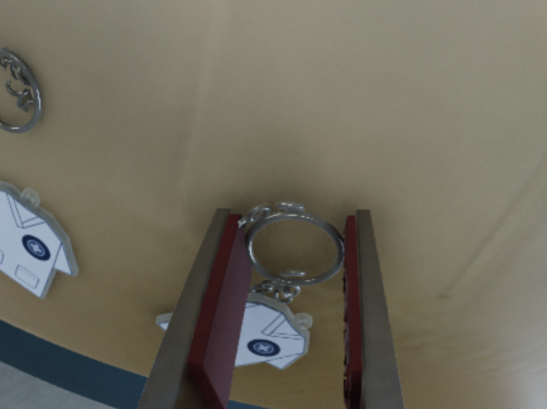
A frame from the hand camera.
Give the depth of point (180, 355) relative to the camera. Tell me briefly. Maybe 72 mm.
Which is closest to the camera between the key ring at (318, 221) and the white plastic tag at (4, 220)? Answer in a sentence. That's the key ring.
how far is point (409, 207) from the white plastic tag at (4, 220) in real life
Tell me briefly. Close to 134 mm.
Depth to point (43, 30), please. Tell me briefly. Somewhere near 91 mm.
